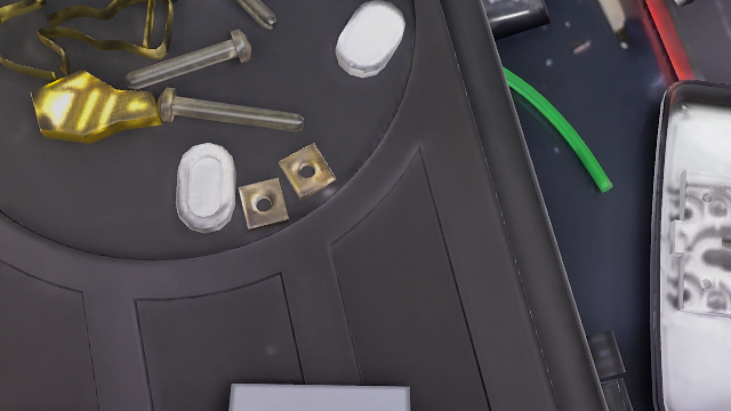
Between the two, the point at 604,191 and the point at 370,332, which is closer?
the point at 370,332

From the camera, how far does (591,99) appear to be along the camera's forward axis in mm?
209

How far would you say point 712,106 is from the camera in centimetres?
20.4

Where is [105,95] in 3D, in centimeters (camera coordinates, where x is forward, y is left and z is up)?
(13.6, 4.4, 1.9)

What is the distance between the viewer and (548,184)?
0.663ft

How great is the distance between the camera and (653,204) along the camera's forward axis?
0.631 ft

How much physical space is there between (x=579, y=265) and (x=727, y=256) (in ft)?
0.111

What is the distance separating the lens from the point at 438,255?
0.134m

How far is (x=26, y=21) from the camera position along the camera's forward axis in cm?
14.3

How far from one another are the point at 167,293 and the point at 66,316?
0.016 metres

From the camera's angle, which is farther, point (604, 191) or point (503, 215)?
point (604, 191)

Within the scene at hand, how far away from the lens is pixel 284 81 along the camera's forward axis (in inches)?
5.60

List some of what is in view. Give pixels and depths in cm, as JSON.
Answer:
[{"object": "spring contact", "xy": [55, 21], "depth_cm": 14.2}, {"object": "shiny brass plate", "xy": [79, 114], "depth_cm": 13.5}, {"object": "loose screw", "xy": [260, 119], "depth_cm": 13.7}, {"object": "square nut", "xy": [258, 192], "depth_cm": 13.5}, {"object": "oval white cap", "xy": [354, 53], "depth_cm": 14.2}]

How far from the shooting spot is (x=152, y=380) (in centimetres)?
12.7

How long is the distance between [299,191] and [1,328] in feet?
0.171

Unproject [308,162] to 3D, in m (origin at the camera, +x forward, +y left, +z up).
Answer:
(0.137, 0.010, 0.007)

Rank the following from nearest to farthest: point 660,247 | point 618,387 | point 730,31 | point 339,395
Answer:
point 339,395 → point 618,387 → point 660,247 → point 730,31

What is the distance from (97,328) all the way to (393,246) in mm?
49
